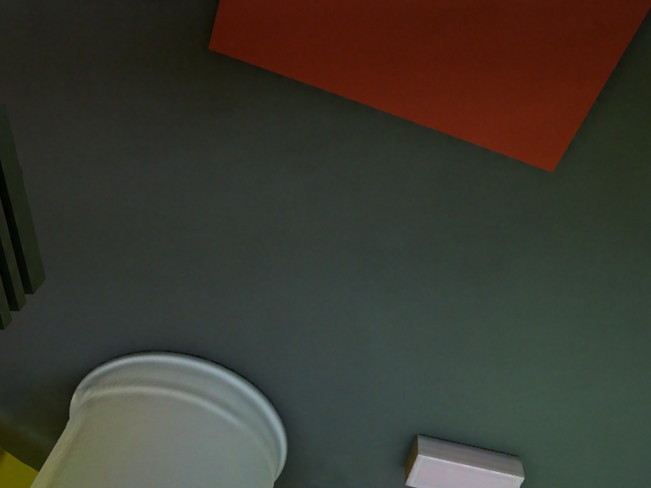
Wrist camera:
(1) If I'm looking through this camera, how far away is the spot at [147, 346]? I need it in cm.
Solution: approx. 26.0 centimeters
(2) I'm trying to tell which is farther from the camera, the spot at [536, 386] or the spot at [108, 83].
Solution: the spot at [536, 386]
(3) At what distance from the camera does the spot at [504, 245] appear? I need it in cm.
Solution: approx. 22.1 centimeters
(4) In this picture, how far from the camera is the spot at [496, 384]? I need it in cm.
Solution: approx. 25.3 centimeters
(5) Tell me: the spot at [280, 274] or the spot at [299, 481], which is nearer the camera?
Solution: the spot at [280, 274]
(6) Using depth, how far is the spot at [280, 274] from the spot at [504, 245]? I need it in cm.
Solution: approx. 7.7 centimeters
